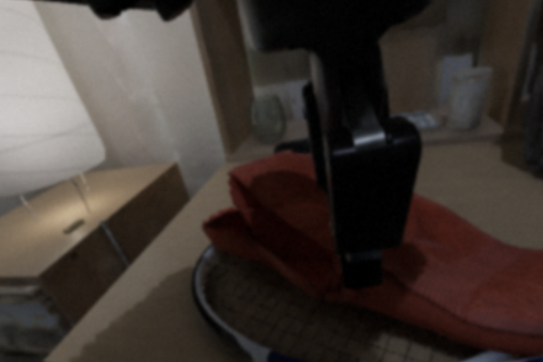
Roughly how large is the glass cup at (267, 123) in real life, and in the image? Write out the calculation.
Real span ≈ 10.6 cm
Edge pixels: (262, 96), (271, 142)
Apparent span = √((271 - 262)² + (142 - 96)²) = 47 px
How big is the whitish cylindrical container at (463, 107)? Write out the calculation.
Real span ≈ 8.6 cm
Edge pixels: (464, 129), (470, 84)
Apparent span = √((470 - 464)² + (129 - 84)²) = 45 px
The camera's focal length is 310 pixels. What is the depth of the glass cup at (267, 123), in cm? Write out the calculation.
Distance = focal length · real span / apparent span = 310 · 10.6 / 47 = 69.9 cm
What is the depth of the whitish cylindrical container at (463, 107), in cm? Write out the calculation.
Distance = focal length · real span / apparent span = 310 · 8.6 / 45 = 59.2 cm
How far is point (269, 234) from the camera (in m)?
0.38
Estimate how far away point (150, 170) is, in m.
0.98
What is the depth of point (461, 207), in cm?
43.7
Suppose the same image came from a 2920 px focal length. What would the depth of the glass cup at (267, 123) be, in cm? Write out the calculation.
Distance = focal length · real span / apparent span = 2920 · 10.6 / 47 = 658.6 cm
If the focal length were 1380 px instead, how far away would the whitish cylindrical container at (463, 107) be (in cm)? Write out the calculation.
Distance = focal length · real span / apparent span = 1380 · 8.6 / 45 = 263.7 cm
